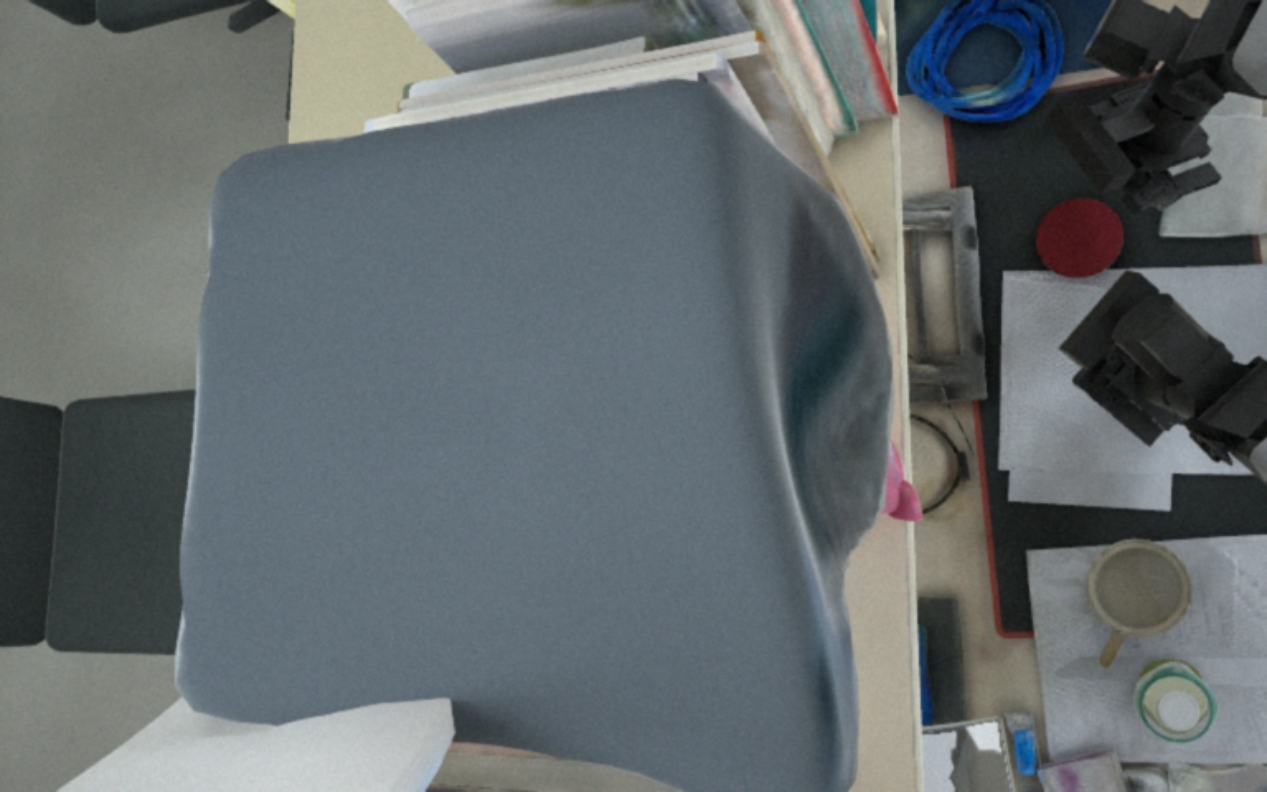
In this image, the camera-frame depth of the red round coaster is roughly 1.24 m.
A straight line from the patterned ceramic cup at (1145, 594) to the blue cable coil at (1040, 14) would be 0.62 m long.
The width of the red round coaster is 0.09 m.
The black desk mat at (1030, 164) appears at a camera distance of 1.27 m.
